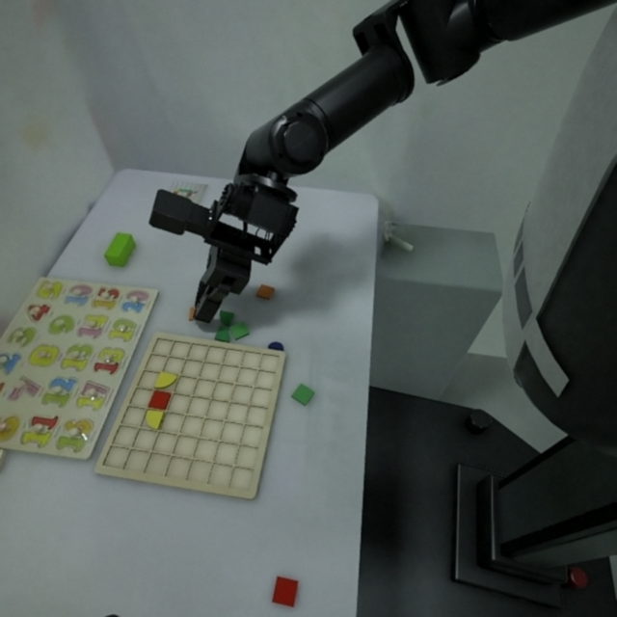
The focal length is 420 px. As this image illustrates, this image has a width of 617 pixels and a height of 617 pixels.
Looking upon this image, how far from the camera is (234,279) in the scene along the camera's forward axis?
2.007 feet

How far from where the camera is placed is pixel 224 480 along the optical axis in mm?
568

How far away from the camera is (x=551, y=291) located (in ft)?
0.912

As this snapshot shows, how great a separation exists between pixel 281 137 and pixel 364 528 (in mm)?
850

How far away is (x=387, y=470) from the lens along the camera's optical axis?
102.6cm

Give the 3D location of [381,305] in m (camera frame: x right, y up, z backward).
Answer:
(0.165, 0.008, -0.951)

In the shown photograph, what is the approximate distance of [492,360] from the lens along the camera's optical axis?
154.2 centimetres

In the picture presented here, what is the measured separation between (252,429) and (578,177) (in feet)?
1.657

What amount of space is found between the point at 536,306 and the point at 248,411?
0.441 meters

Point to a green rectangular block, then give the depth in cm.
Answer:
(126,247), 80.3 cm

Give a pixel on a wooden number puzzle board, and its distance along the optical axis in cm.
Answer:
[76,340], 68.1 cm

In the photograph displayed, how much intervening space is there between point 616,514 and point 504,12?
0.614 metres

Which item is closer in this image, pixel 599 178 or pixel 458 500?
pixel 599 178

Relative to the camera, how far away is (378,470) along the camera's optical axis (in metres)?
1.025

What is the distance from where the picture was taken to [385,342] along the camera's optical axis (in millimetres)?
1072

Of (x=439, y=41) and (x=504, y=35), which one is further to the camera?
(x=439, y=41)

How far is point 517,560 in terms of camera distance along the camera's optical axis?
0.812m

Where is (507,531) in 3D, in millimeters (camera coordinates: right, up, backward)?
(385, -432, -812)

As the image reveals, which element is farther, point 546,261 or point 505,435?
point 505,435

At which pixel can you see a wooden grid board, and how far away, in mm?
[212,400], 637 mm
